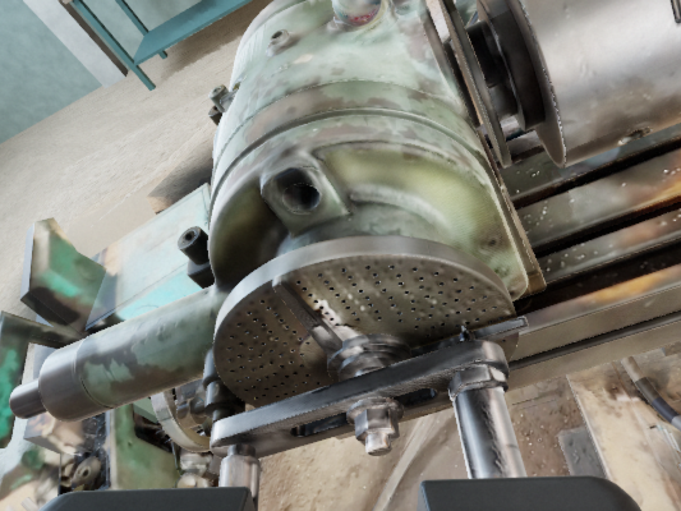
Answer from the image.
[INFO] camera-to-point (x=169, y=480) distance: 1.69m.
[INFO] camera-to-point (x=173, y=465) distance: 1.75m.
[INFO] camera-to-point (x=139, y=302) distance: 1.88m.
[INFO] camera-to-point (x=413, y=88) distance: 0.28m.
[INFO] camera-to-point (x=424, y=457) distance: 1.43m.
